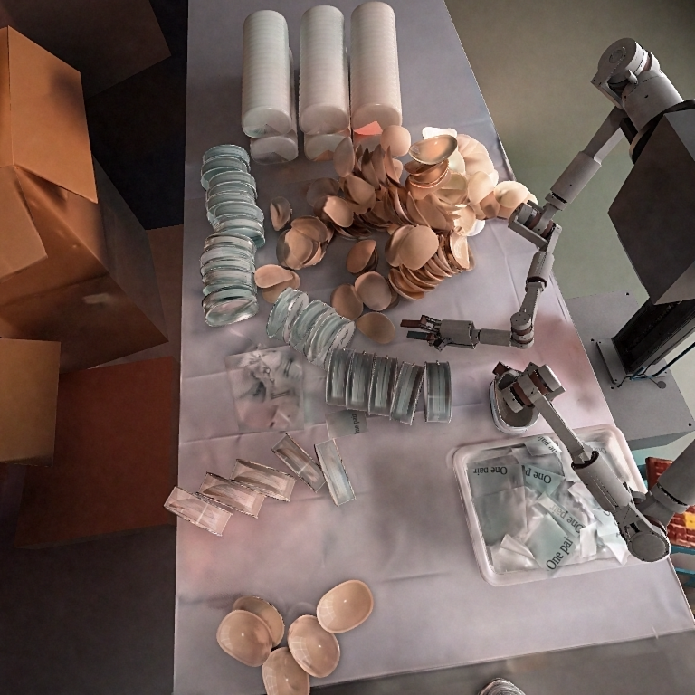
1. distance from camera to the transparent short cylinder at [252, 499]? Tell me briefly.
It's about 1.167 m away.
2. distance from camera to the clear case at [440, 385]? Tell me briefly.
It's about 1.232 m away.
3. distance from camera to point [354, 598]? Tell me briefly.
It's about 1.128 m away.
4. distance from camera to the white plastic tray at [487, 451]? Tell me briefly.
It's about 1.152 m away.
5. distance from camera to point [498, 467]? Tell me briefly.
It's about 1.124 m away.
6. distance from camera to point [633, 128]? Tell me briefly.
It's about 1.102 m away.
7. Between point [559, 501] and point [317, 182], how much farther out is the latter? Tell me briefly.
0.463 m farther.
